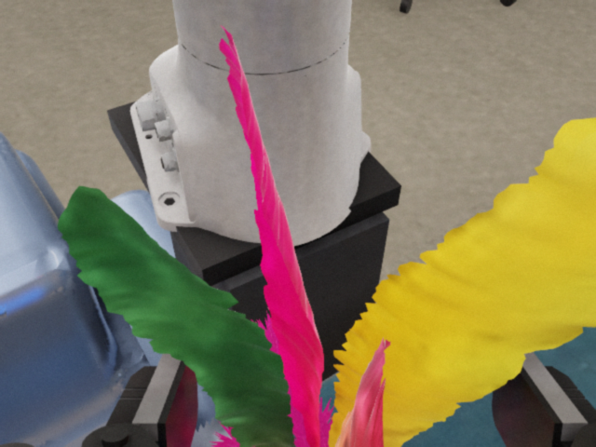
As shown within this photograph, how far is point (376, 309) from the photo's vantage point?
0.147m

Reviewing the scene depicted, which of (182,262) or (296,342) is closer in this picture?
(296,342)

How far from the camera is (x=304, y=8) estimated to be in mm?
354

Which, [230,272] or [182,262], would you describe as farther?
[182,262]

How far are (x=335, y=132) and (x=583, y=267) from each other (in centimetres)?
33.1

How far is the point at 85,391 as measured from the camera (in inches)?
21.55

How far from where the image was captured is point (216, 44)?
1.213ft

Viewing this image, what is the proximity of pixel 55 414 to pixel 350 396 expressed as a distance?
17.52 inches

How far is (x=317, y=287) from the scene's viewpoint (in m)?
0.527

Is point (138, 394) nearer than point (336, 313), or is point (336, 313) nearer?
point (138, 394)

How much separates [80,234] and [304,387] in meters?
0.104

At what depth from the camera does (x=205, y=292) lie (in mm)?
122

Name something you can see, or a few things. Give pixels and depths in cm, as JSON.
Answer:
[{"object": "colorful feather toy", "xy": [498, 272], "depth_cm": 12.5}]

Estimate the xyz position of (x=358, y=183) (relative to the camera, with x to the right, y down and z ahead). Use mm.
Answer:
(47, -31, 508)

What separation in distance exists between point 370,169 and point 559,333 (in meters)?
0.390

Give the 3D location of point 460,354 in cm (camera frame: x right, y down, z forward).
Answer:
(3.6, 2.9, 14.4)

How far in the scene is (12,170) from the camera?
50.9cm

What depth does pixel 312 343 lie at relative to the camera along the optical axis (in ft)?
0.589
